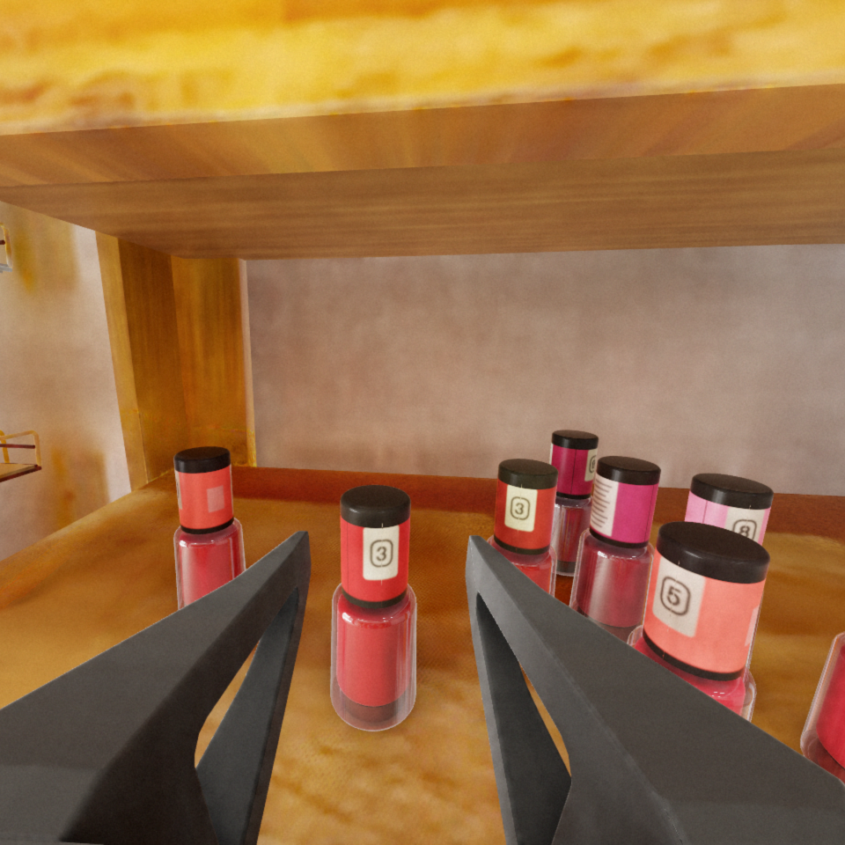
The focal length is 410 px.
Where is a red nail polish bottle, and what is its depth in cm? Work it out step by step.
Pixel: (371, 691)
Endpoints: (331, 656), (416, 657)
Apparent size = sqrt((416 - 331)^2 + (657 - 656)^2) = 85 px
Physical size: about 2.8 cm
Depth = focal length * physical size / apparent size = 410 * 2.8 / 85 = 13.5 cm
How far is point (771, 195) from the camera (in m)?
0.208
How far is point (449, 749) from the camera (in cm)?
12.5
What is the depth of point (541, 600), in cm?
7.3
